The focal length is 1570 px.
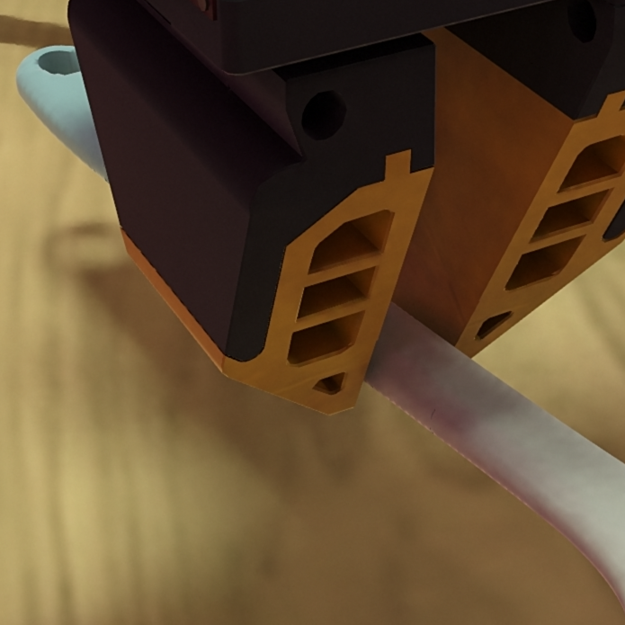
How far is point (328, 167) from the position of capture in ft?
0.607

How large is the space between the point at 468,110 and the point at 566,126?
0.023m

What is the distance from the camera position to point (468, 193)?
0.228 metres

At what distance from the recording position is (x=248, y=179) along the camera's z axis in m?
0.183

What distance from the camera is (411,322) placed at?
243 millimetres

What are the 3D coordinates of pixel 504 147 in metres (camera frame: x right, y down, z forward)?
(0.026, -0.023, 0.217)

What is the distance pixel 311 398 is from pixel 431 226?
33mm

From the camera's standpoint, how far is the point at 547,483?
0.201m

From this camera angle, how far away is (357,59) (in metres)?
0.180

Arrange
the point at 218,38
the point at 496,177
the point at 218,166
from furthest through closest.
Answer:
the point at 496,177 → the point at 218,166 → the point at 218,38

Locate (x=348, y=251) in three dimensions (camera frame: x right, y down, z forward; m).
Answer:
(0.005, -0.008, 0.205)

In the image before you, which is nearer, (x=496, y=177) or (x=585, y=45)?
(x=585, y=45)

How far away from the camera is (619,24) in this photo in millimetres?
190

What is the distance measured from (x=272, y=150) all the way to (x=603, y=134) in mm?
49

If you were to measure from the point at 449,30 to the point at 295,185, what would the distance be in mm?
50

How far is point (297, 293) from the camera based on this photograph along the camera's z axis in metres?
0.203

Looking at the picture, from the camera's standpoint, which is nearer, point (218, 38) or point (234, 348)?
point (218, 38)

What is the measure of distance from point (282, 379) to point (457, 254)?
3.4 cm

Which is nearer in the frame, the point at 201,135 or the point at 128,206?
the point at 201,135

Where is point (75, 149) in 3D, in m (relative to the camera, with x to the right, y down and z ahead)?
(-0.049, -0.033, 0.320)

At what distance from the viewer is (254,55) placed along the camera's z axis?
166 mm

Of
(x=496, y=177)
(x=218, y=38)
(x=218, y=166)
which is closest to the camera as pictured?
(x=218, y=38)

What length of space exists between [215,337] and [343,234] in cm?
2.2
